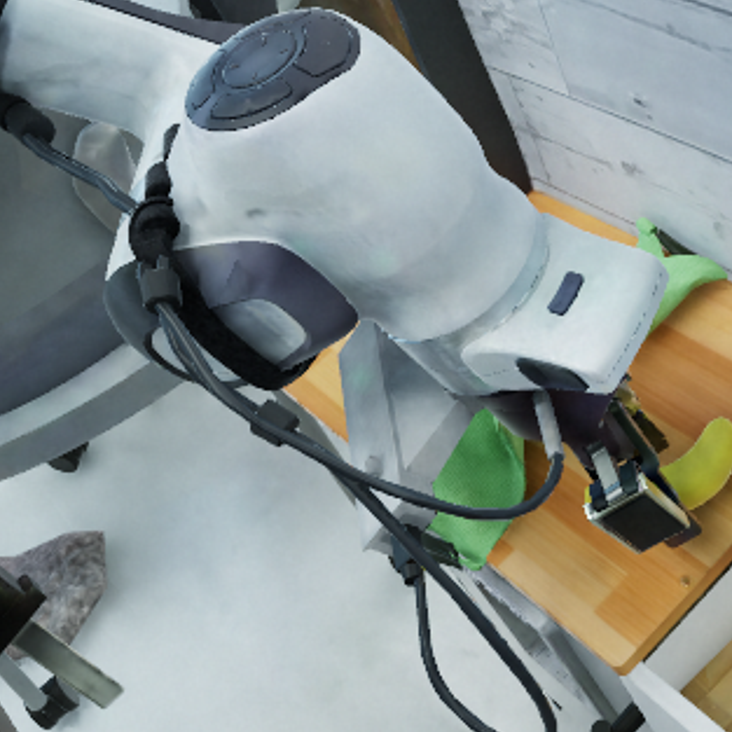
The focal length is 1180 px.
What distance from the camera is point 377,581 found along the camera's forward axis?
1473mm

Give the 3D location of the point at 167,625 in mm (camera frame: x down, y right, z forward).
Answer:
(337, -252, 1582)

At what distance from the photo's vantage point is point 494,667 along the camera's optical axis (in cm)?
131.9

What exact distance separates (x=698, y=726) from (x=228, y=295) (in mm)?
333

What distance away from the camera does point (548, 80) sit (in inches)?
30.48

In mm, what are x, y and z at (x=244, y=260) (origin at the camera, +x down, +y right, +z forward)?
(-42, -47, 476)

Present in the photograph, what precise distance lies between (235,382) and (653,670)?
29.4 centimetres

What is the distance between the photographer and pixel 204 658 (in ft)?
4.983

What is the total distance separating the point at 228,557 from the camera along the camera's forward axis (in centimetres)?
161.1

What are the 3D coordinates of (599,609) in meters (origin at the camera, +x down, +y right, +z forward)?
(0.137, 0.132, 0.651)

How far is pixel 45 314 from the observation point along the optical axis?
3.994 ft

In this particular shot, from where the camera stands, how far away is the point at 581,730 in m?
1.224

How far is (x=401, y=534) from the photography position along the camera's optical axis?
1.442 ft

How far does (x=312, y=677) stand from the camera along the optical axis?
1.426 meters
